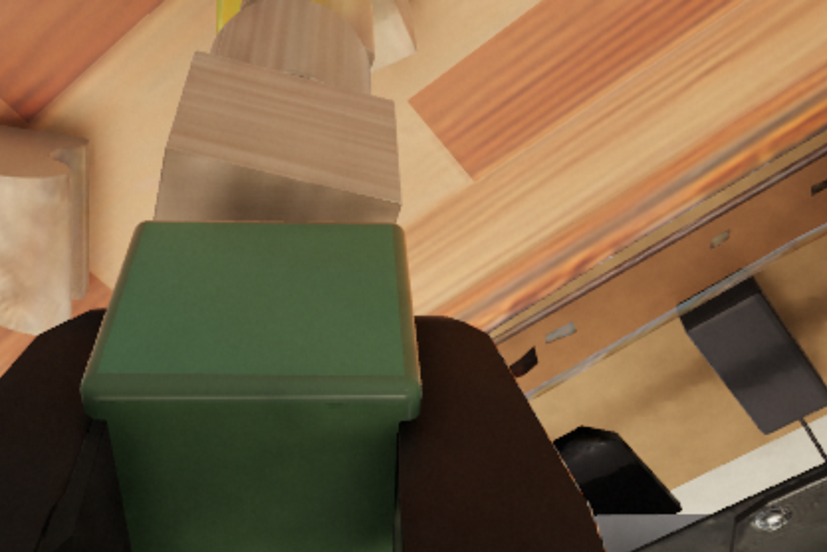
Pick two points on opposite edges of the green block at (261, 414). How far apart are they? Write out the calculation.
Actual size ~ 2.8 cm
Endpoints: (85, 414), (420, 414)
Size in the image = 420 - 85 = 335 px
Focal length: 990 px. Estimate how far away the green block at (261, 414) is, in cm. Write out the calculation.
Depth = focal length * actual size / size in the image = 990 * 2.8 / 335 = 8.3 cm
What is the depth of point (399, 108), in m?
0.268
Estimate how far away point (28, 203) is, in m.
0.253
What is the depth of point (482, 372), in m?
0.091
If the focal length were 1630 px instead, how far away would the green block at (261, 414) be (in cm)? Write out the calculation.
Depth = focal length * actual size / size in the image = 1630 * 2.8 / 335 = 13.6 cm
